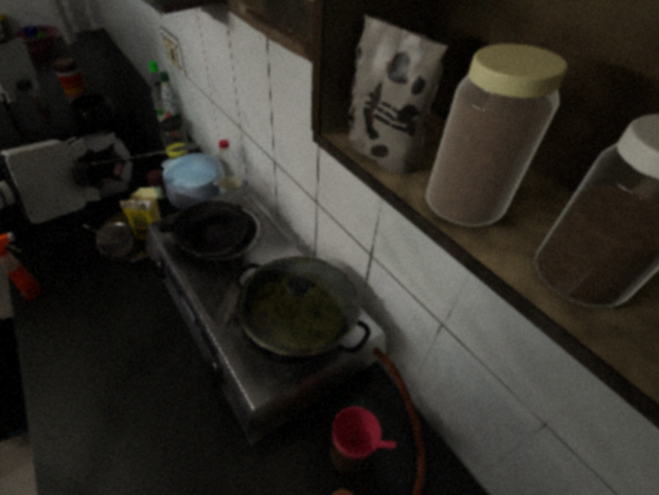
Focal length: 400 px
I need to know which is nearer the camera, the surface at (430, 396) or the orange spray bottle seen at (26, 280). -> The surface at (430, 396)
Checking: how far is the packet seen at (410, 91) from my camera right now? -> 39.5 cm
Depth of the cookware seen at (299, 308) from the viewer? -> 76.2 cm
Please report the distance between the lens and the pink utensil seen at (348, 439). -> 76.1 cm
If you stretched a string from the pink utensil seen at (348, 439) straight to the yellow lidded jar seen at (489, 130), how long would it be? -> 64.0 cm
How far back from the lens is the surface at (467, 61)? -> 49.2 cm
